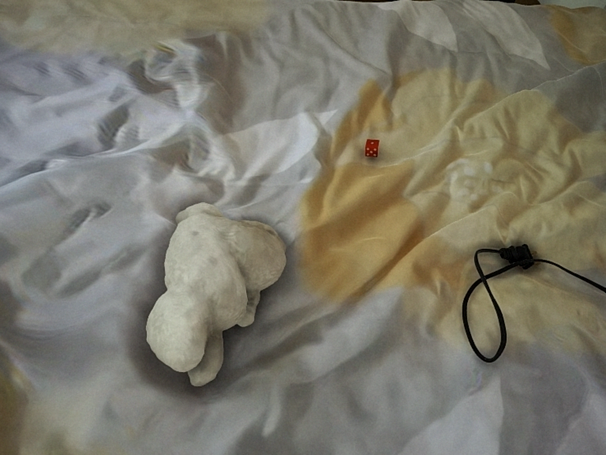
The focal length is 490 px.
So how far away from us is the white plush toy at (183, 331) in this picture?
374 mm
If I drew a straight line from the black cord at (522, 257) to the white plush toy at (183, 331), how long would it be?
357 mm
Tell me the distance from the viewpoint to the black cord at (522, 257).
516 mm
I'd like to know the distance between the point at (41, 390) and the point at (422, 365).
325 mm
